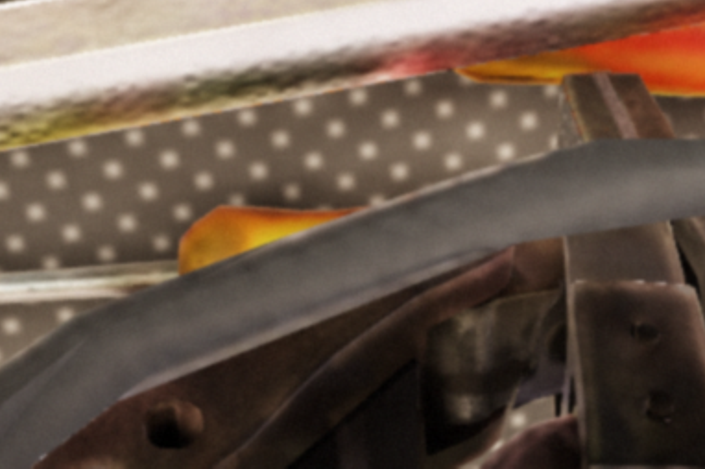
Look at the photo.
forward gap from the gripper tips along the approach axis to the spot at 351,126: 1.0in
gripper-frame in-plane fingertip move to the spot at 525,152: 0.2in left / 0.7in down
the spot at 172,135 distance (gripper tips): 2.9in
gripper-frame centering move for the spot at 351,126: 1.5in left / 0.4in down
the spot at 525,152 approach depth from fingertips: 1.1in
